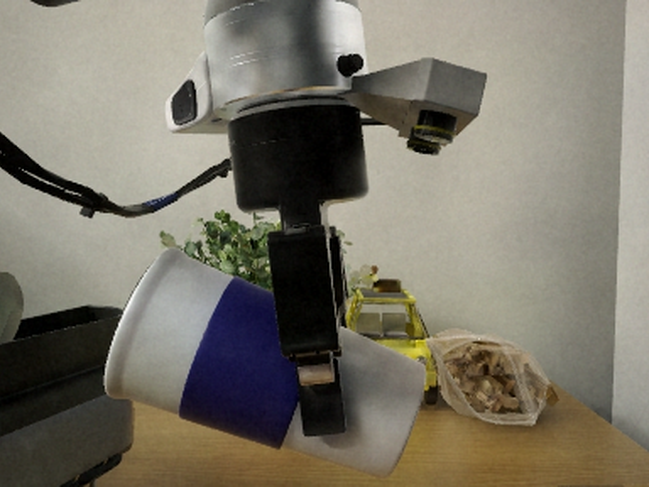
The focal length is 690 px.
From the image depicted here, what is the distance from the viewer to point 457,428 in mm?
725

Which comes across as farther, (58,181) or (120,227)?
(120,227)

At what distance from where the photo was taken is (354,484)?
575 mm

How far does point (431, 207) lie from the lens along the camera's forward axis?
1026mm

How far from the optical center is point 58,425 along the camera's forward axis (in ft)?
1.366

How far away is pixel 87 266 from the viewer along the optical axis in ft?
3.358

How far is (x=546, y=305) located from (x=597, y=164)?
0.735 ft

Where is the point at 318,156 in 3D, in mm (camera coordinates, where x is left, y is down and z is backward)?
(3, -44, -353)

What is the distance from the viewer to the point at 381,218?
1026 millimetres

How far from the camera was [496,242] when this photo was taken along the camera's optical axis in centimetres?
103.1

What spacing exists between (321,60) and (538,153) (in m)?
0.749

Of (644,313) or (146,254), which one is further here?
(146,254)

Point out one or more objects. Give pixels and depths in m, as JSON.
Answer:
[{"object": "clear plastic bag", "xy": [472, 386], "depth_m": 0.760}, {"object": "white tumbler", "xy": [210, 333], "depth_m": 0.354}]

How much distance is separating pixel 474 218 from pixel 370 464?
2.334ft

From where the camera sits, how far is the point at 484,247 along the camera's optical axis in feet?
3.382

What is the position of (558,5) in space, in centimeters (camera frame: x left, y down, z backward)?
(-34.6, -35.1, -101.4)

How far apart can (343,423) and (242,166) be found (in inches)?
5.60
